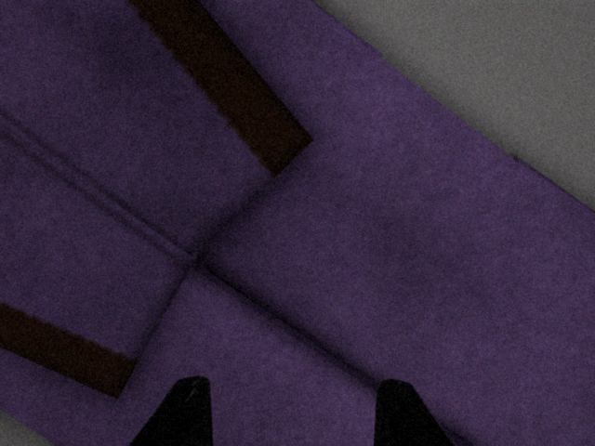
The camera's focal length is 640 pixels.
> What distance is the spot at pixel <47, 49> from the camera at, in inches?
7.0 in.
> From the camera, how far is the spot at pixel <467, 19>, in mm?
184 mm.
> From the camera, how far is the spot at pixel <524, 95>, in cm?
18.8 cm.
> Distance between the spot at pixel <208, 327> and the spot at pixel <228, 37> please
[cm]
8.5 cm.
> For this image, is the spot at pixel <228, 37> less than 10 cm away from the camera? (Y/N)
N.
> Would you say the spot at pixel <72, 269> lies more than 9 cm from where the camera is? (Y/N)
Y.
